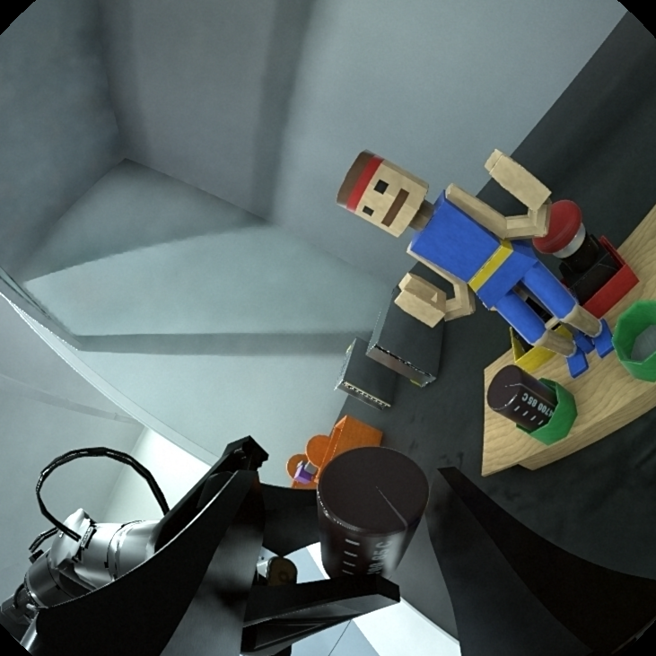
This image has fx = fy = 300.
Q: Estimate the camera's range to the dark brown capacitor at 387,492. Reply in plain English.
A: 6.5cm from the camera.
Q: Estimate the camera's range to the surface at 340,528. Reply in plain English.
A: 5.8cm from the camera.
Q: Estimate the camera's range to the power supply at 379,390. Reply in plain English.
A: 51.3cm from the camera.
